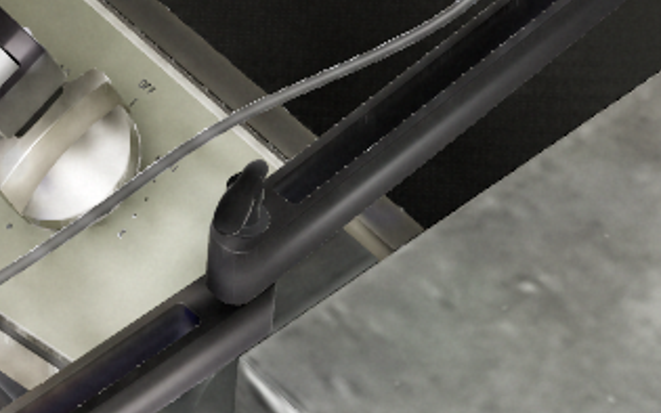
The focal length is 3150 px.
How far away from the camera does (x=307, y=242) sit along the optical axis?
937mm

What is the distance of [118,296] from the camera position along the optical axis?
1057 mm

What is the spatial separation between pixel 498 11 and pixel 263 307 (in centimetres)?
12.4

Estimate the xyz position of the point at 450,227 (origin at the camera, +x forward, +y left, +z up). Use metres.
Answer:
(1.044, -0.040, -0.007)

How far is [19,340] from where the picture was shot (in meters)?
1.06

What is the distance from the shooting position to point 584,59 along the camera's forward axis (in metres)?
1.10

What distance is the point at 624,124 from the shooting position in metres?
1.08

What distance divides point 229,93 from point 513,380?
0.497ft

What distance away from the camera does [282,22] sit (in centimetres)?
110.3

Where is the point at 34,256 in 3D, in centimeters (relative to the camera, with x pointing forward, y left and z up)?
(88.8, 8.4, -1.4)

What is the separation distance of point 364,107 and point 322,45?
0.15m

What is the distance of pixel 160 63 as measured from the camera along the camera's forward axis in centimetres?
108.3

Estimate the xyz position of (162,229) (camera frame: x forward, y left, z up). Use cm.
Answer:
(106.1, 5.7, -0.8)

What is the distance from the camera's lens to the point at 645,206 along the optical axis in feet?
3.47

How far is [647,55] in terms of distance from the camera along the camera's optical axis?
110.6 centimetres
